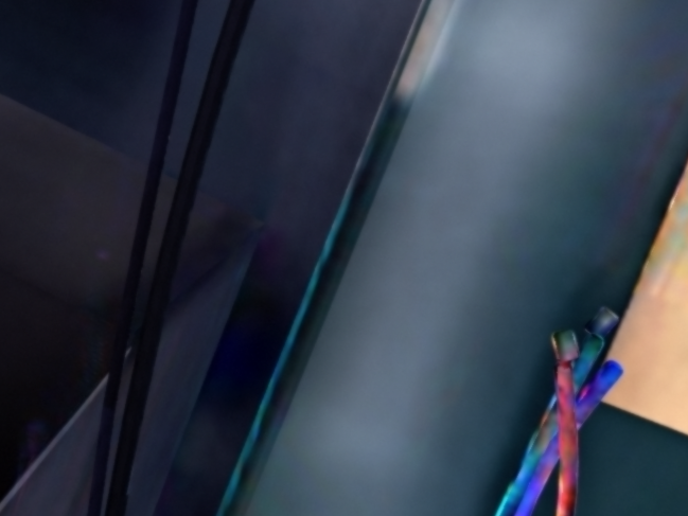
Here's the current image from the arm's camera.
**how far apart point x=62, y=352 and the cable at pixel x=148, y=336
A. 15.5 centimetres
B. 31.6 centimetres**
B.

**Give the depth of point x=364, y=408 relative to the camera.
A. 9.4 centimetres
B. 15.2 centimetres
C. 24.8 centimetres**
C.

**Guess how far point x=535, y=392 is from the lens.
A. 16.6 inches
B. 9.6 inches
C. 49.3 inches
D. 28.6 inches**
B.

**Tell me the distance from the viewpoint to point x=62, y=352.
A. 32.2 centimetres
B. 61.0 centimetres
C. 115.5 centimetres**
B.

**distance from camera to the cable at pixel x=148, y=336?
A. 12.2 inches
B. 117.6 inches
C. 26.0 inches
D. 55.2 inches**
A.

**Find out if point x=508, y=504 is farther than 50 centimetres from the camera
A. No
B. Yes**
A.

